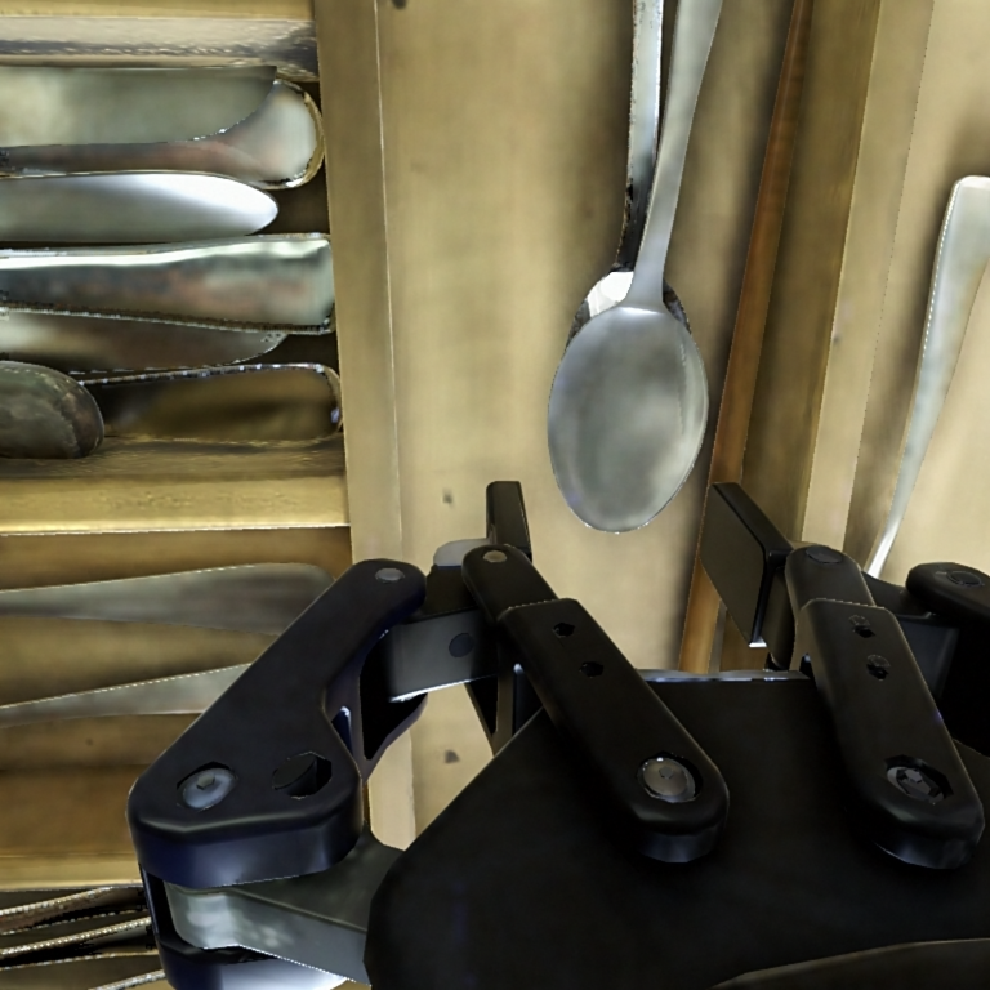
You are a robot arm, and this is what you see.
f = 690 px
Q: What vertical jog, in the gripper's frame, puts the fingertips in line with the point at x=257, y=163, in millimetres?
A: 78 millimeters up
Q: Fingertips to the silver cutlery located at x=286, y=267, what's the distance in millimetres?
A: 93 millimeters
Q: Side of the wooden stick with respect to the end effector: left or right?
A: right
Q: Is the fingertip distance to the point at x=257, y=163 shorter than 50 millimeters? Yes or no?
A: no
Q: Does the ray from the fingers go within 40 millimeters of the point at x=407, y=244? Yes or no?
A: no
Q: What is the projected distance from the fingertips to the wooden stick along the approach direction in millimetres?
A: 8 millimeters
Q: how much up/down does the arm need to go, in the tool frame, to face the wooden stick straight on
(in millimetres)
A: 37 millimeters up
